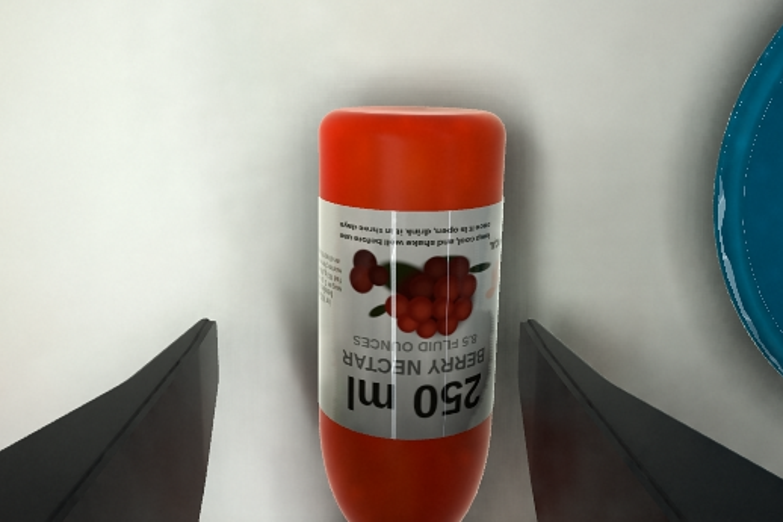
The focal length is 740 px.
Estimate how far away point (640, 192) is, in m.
0.141
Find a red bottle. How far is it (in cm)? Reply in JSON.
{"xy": [437, 212], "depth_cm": 11.5}
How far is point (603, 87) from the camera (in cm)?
13.8
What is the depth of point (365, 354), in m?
0.121
